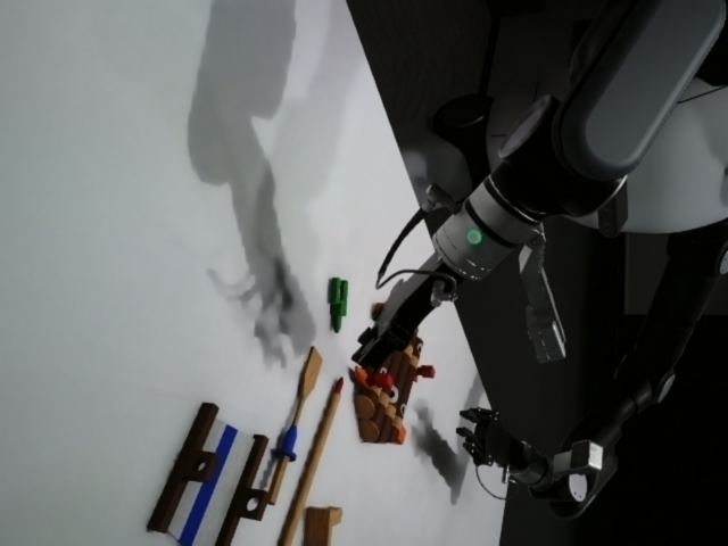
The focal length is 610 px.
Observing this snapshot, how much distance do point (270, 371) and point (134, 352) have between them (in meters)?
0.179

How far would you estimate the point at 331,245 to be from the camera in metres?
0.728

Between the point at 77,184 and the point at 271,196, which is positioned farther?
the point at 271,196

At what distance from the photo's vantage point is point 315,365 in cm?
67.8

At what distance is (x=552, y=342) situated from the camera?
540 millimetres

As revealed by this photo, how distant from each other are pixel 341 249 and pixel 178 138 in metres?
0.294

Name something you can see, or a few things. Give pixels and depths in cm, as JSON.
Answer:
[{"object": "oar", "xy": [287, 451], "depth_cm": 60.0}, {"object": "green forked peg", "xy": [341, 300], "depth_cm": 72.5}, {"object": "mast", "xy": [297, 511], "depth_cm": 63.1}, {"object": "sail", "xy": [206, 496], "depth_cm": 51.5}, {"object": "log", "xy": [364, 396], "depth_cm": 76.1}, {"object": "wooden bracket", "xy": [328, 515], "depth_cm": 65.4}]

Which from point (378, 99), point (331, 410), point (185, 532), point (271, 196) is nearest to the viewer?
point (185, 532)

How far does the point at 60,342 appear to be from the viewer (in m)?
0.397

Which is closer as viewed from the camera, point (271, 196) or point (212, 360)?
point (212, 360)

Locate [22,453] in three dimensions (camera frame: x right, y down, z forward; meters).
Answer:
(-0.208, 0.110, 0.371)

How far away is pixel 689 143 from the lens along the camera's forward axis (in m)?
0.845

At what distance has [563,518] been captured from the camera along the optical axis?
3.436 ft

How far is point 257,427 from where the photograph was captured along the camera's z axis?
0.588 m

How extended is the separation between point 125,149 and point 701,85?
74.1cm

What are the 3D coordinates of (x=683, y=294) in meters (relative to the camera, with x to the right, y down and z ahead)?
(0.570, 0.038, 1.090)

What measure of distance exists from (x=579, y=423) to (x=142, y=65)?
3.180ft

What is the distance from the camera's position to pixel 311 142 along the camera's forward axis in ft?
2.258
